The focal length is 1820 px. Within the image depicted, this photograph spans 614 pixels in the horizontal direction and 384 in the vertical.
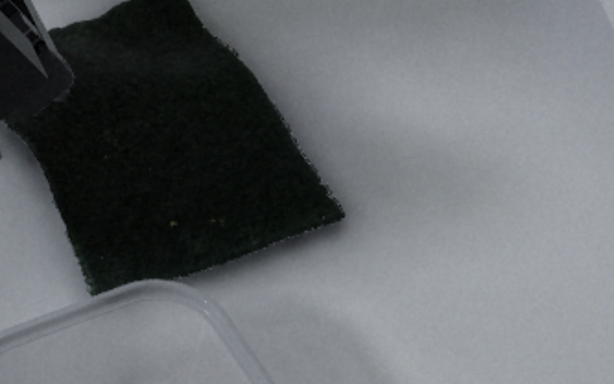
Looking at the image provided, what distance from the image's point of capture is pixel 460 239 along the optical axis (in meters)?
0.793

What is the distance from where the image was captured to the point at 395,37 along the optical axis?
0.864 m

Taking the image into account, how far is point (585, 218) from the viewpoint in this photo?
32.05 inches

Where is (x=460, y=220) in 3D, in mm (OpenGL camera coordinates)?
(67, -13, -800)

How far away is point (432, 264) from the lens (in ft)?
2.563

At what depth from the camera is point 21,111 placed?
0.765 m

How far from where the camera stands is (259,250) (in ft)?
2.506

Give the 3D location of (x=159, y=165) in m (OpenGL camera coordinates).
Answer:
(-0.062, 0.011, -0.767)

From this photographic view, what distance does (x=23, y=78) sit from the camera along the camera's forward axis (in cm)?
56.9

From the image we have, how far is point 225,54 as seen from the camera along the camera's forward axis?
0.822 meters

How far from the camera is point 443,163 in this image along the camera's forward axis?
81.9 cm

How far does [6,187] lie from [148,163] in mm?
61

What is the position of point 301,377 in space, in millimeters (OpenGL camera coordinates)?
(-2, -75, -732)
